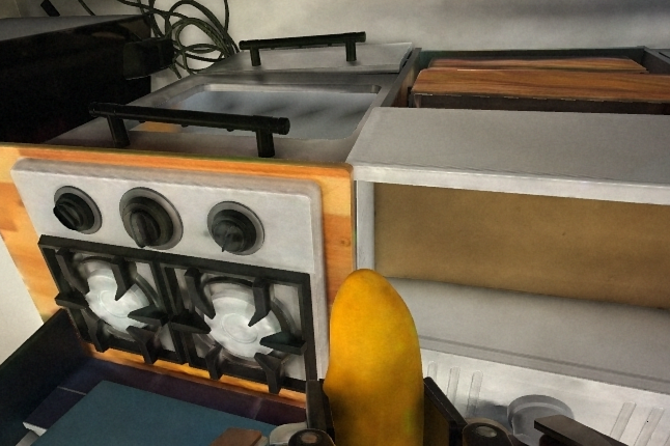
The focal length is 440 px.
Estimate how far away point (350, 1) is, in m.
0.775
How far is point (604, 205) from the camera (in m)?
0.347
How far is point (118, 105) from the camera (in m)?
0.423
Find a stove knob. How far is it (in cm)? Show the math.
Position in the image: (158, 224)
Edges: (129, 200), (164, 243)
Size in pixels = sqrt((164 - 129)^2 + (243 - 200)^2) = 55 px
Physical size ≈ 4.6 cm
Distance from the camera = focal length * physical size / size in pixels = 440 * 4.6 / 55 = 36.8 cm
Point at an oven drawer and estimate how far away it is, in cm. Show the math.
Position in the image: (380, 53)
Edges: (303, 36), (303, 74)
Size in pixels = 74 - 36 = 38 px
Physical size ≈ 6.1 cm
Distance from the camera = focal length * physical size / size in pixels = 440 * 6.1 / 38 = 70.6 cm
